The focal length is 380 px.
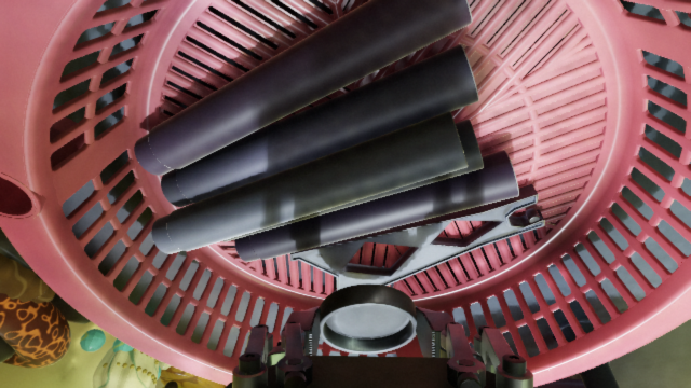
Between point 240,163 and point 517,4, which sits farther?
point 240,163

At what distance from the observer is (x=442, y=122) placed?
5.90 inches

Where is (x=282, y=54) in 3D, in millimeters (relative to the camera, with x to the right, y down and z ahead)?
(-25, -55, 151)

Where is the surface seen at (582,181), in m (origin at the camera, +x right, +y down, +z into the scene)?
(0.128, -0.007, 0.208)

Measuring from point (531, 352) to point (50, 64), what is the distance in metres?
0.40

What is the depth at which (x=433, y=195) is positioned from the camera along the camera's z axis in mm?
189

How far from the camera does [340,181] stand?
161 mm

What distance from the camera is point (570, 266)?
0.883 ft

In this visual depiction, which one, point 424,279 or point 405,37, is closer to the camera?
point 405,37

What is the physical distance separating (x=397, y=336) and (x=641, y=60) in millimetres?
179

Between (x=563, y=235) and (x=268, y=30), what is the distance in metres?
0.20

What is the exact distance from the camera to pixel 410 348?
0.884 ft

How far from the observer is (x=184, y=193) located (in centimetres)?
19.0

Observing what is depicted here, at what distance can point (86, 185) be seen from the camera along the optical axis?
0.23 meters

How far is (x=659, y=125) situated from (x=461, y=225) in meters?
0.11

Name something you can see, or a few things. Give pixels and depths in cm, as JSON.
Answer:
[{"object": "dark tube", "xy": [158, 154], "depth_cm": 17.4}, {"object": "black round cap", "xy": [374, 322], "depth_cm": 22.2}]

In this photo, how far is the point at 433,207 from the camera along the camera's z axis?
7.51 inches

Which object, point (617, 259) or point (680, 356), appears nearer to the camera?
point (617, 259)
